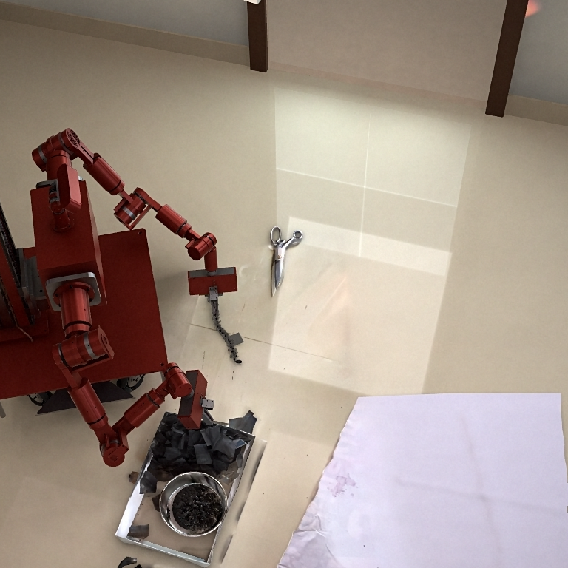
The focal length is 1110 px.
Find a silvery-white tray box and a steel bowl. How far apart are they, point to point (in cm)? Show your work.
Silvery-white tray box: at (136, 513), depth ~ 342.6 cm
Steel bowl: at (199, 478), depth ~ 344.7 cm
Difference in the image plane ~ 22.2 cm
Depth difference = 344.7 - 342.6 = 2.1 cm
Straight-line distance = sqrt(difference in the image plane**2 + depth difference**2) = sqrt(22.2**2 + 2.1**2) = 22.3 cm
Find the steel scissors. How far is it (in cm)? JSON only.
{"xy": [276, 274], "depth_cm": 389.1}
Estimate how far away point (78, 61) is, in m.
4.621
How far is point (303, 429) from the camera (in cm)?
355.0
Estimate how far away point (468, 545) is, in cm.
328.2
